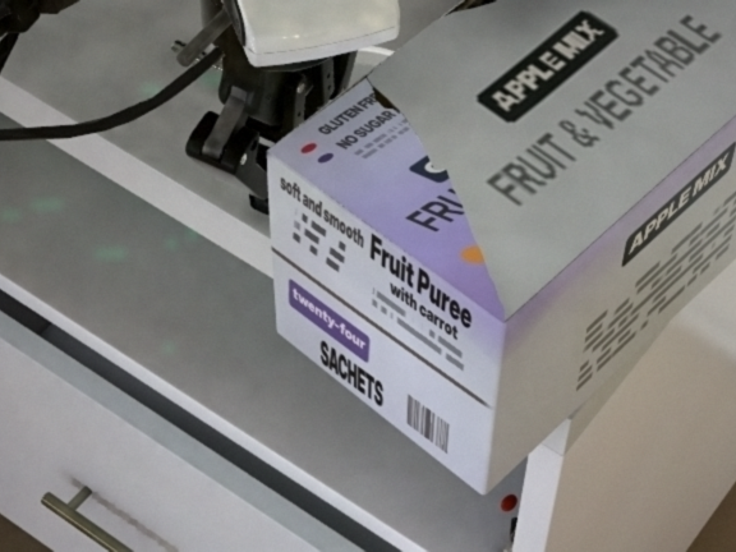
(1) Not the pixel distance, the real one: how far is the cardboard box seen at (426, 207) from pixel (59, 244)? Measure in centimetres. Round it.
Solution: 48 cm
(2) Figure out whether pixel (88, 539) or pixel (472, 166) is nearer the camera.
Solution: Pixel (472, 166)
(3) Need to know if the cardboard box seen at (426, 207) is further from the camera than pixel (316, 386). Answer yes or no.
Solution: No
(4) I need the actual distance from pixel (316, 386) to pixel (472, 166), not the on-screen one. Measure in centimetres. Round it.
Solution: 38 cm
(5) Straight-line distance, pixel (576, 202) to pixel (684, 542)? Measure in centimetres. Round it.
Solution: 68 cm
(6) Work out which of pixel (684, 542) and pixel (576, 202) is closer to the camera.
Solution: Pixel (576, 202)
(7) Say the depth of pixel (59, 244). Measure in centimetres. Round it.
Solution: 123 cm
